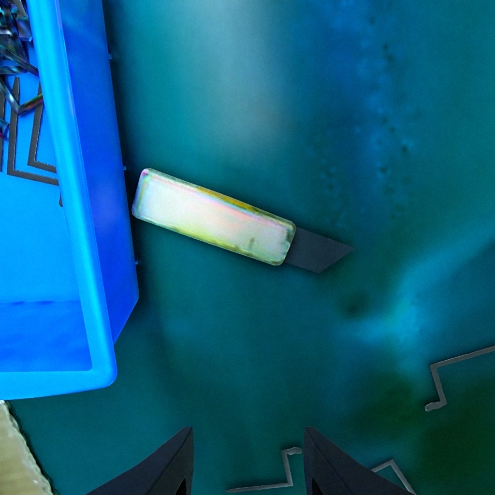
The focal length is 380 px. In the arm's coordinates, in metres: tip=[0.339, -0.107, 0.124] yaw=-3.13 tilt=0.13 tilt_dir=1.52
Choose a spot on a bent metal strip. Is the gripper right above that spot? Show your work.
Bent metal strip: at (294, 449)
Going straight down, the gripper lands at: (249, 316)
Gap right in the picture ≈ 0.027 m
Gap up in the picture ≈ -0.087 m
Picture right, in the arm's axes = (cos(yaw), sin(yaw)) = (cos(-3.13), sin(-3.13)) = (-1.000, -0.012)
Picture up, in the arm's axes = (-sin(yaw), cos(yaw)) = (0.012, -1.000)
Move = gap right × picture right + gap up × picture up = 0.027 × (-1.000, -0.012) + (-0.087) × (0.012, -1.000) = (-0.028, 0.087) m
Target = tip + move = (0.339, -0.107) + (-0.028, 0.087) = (0.311, -0.020) m
Distance to move = √((-0.028)² + 0.087²) = 0.091 m
Lined up (within 0.02 m)? 0.091 ≥ 0.02, so no
